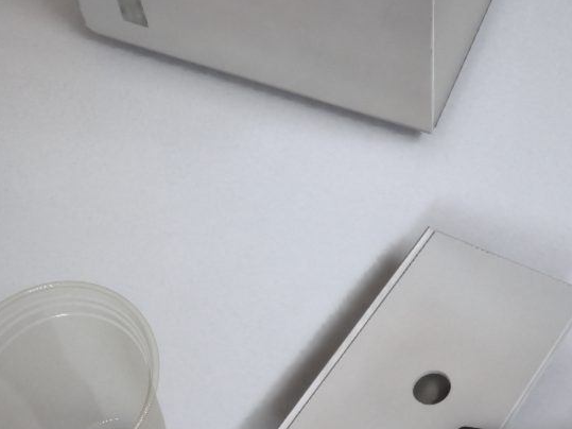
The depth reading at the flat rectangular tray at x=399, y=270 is 28.0 inches.
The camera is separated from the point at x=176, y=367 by 29.1 inches.
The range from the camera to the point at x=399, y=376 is 26.3 inches.
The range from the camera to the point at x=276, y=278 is 30.0 inches.
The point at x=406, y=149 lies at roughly 31.3 inches from the camera.
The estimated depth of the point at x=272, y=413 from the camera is 28.4 inches.
